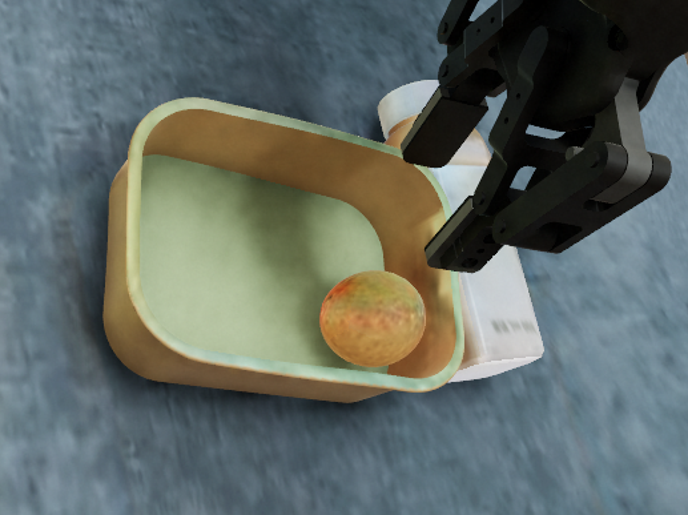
(1) Could a parallel gripper set to 7.8 cm close around the orange red round fruit? Yes or no?
Solution: Yes.
